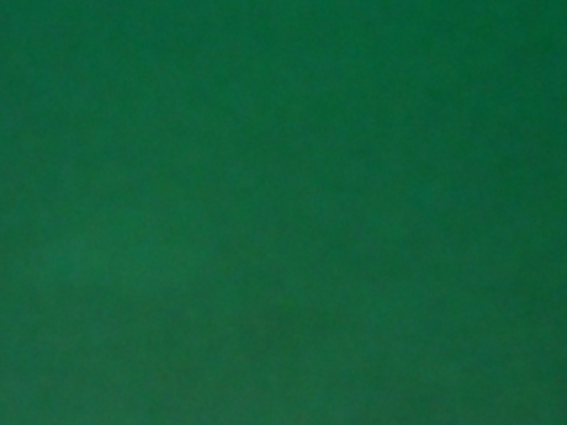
What's the camera depth reading for pixel (24, 277)? (Unit: cm) 38.0 centimeters.
If I'm looking through this camera, how far away is pixel (359, 261)? (Unit: cm) 39.0 centimeters.
What distance is pixel (523, 152) from the camera at? (Unit: cm) 40.5 centimeters.
Tell me the distance between the camera and pixel (398, 91). (Unit: cm) 40.8 centimeters.
For this image, determine the depth of pixel (183, 95). (Unit: cm) 40.2 centimeters.
Tell me the distance between pixel (359, 261) and pixel (519, 109). (Unit: cm) 7.0 centimeters.
Depth of pixel (519, 109) from the viewer? (Unit: cm) 40.9 centimeters.
